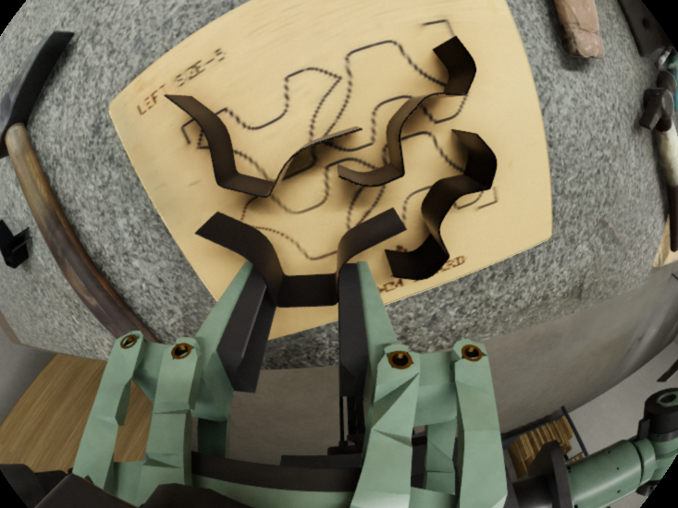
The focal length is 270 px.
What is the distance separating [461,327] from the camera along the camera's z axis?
186mm

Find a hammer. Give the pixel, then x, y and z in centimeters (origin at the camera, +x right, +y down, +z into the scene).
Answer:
[54,236], at (-20.2, -1.2, 11.9)

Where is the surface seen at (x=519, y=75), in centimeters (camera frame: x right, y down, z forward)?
(8.6, -8.4, 9.0)

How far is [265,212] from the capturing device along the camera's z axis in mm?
123

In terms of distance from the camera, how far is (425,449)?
0.858 ft

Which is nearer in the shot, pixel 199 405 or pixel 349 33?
pixel 199 405

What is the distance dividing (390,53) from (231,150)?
0.259 ft

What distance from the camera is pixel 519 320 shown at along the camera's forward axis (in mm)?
187

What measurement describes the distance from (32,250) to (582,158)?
46.6 centimetres

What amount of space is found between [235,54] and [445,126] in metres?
0.095

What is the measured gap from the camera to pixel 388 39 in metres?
0.087

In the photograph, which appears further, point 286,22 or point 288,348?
point 288,348

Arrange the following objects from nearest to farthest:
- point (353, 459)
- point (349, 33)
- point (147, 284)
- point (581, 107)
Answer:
1. point (349, 33)
2. point (581, 107)
3. point (147, 284)
4. point (353, 459)

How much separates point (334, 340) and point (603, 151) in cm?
24.3

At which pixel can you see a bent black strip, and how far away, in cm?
(233,233), 10.2 cm

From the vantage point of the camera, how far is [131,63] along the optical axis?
95 millimetres

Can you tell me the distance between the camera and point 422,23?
0.271 ft

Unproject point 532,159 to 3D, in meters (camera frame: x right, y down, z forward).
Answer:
(0.099, -0.048, 0.110)

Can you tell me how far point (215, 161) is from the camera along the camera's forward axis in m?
0.090
